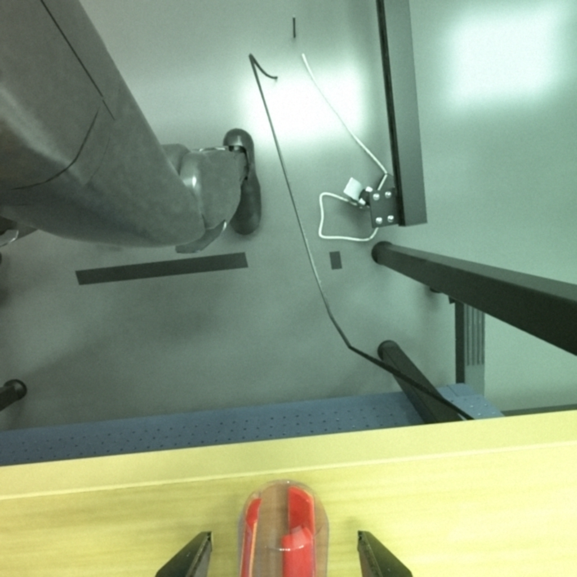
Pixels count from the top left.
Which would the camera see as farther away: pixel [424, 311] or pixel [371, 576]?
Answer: pixel [424, 311]
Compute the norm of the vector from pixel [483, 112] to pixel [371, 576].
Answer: about 32.8 inches
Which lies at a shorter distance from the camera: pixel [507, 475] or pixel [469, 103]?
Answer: pixel [507, 475]
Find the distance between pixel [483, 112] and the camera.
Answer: about 26.8 inches
